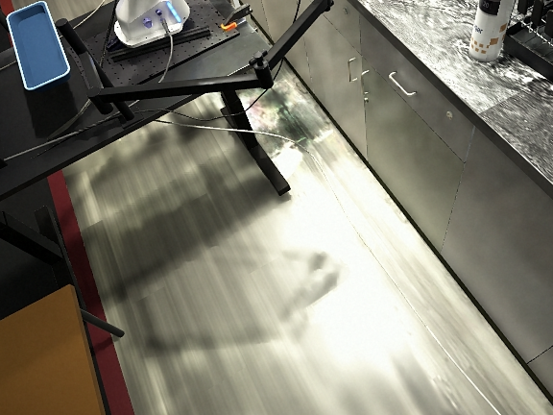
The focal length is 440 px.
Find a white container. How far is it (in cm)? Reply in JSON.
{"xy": [494, 23], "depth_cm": 97.5}
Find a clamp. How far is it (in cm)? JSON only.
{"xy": [231, 18], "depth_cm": 130.7}
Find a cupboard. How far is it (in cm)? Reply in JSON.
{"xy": [347, 109], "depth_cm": 183.9}
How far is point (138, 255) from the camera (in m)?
1.848
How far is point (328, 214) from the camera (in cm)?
184.5
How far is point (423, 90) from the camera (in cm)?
118.3
